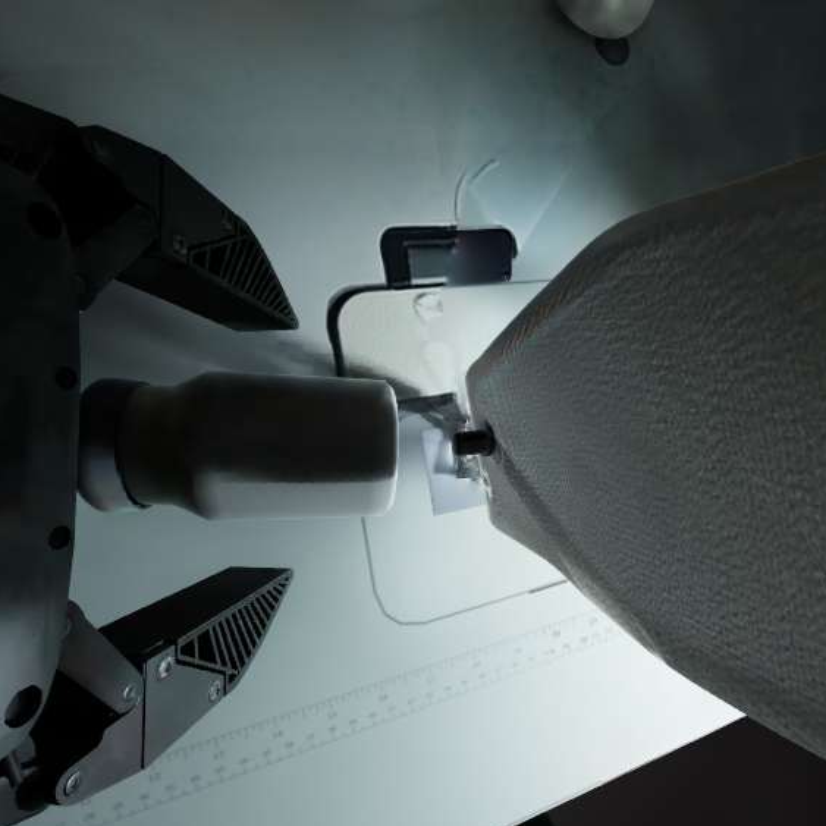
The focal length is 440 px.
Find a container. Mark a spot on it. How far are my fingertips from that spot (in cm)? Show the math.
Where the fingertips would meet: pixel (286, 447), depth ≈ 19.4 cm
Container: pixel (352, 455), depth ≈ 15.9 cm
Forward = object depth - fingertip depth = 15.9 - 19.4 = -3.5 cm
Right of the fingertips ≈ 3.6 cm
Down from the fingertips ≈ 0.1 cm
Total distance = √(forward² + right² + down²) = √((-3.5)² + 3.6² + 0.1²) = 5.0 cm
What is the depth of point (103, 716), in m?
0.093
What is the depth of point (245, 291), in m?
0.139
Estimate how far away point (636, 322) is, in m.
0.076
